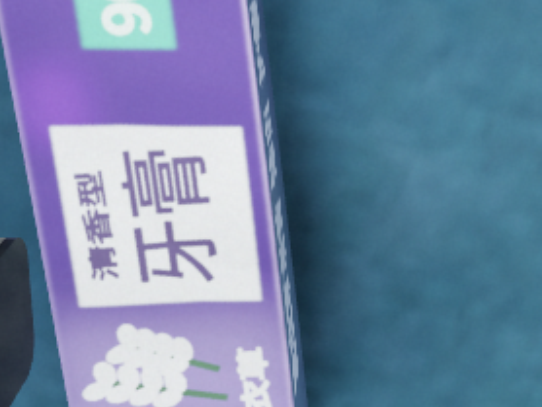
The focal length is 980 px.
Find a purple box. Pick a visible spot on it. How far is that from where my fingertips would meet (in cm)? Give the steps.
Where the fingertips would meet: pixel (319, 282), depth ≈ 15.2 cm
Purple box: pixel (77, 2), depth ≈ 22.8 cm
Ahead = object depth - fingertip depth = 22.8 - 15.2 = 7.6 cm
Right of the fingertips ≈ -5.8 cm
Down from the fingertips ≈ -5.2 cm
Straight-line distance = sqrt(ahead^2 + right^2 + down^2) = sqrt(7.6^2 + (-5.8)^2 + (-5.2)^2) = 10.9 cm
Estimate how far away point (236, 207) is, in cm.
24.2
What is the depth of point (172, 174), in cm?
23.9
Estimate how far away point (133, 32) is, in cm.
23.0
